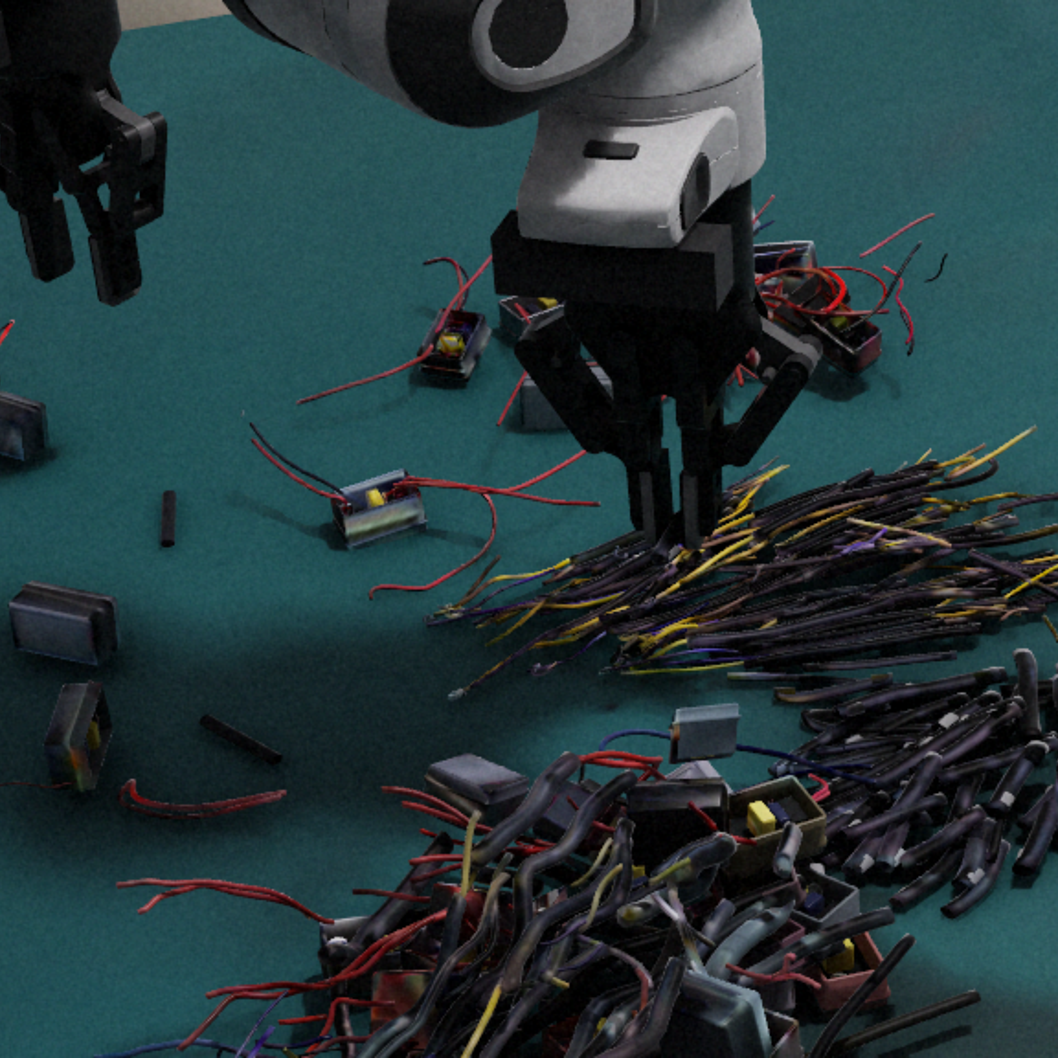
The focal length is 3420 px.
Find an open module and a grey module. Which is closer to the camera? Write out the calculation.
Open module: at (467, 333), depth ≈ 175.9 cm
Grey module: at (94, 640), depth ≈ 152.3 cm
Comparison: 152.3 < 175.9
Answer: grey module
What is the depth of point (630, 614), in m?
1.53
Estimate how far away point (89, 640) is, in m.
1.52
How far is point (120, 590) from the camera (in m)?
1.60
